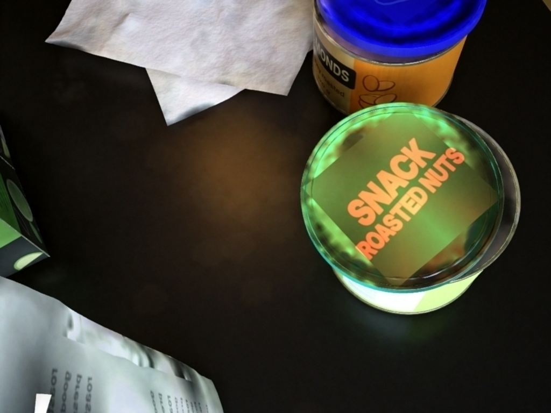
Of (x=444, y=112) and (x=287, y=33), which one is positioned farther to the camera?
(x=287, y=33)

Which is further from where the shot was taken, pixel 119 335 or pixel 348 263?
pixel 348 263

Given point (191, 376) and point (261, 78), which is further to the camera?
point (261, 78)

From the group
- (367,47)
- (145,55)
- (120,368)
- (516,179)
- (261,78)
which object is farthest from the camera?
(145,55)

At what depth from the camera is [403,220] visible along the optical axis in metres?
0.255

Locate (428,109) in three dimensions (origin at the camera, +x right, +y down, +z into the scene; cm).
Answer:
(6.8, -4.3, 26.9)

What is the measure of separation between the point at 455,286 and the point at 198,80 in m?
0.195

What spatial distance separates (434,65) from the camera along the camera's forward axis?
302 millimetres

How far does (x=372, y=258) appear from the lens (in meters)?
0.253

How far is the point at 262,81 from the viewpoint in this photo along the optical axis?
13.41 inches

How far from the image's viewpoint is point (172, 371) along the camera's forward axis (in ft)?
0.715

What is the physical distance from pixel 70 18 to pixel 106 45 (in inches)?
1.74

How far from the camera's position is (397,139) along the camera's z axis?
10.51 inches

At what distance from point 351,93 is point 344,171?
0.079m

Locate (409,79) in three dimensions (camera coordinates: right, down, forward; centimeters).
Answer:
(6.8, -6.5, 30.7)

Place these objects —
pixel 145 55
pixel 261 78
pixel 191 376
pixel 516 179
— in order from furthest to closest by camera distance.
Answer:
pixel 145 55
pixel 261 78
pixel 516 179
pixel 191 376

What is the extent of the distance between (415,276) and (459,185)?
0.145 ft

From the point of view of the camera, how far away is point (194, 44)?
0.363 metres

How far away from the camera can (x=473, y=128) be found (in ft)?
0.902

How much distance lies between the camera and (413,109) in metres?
0.270

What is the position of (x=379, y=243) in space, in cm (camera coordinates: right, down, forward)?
(4.4, 1.6, 25.4)

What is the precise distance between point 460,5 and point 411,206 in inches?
4.38

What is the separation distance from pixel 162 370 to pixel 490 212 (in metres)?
0.146
